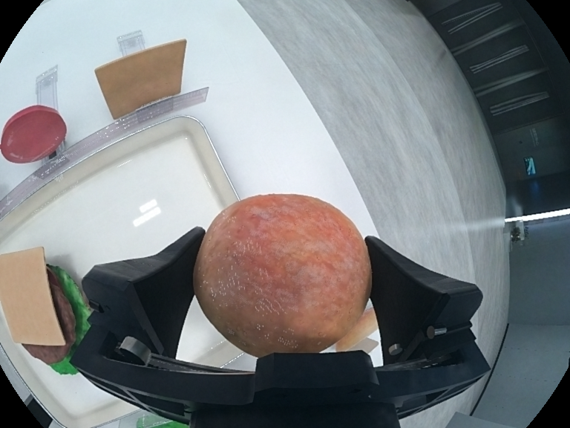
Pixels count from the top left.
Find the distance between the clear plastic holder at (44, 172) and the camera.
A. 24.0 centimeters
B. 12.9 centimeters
B
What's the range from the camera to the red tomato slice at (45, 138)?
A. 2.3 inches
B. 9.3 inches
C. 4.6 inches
C
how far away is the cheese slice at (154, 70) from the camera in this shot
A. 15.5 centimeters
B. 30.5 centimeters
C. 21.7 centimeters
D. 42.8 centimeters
A
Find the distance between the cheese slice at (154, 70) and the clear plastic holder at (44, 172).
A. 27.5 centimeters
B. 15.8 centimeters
B
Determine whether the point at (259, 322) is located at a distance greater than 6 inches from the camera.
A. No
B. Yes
A
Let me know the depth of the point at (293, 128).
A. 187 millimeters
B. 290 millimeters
B
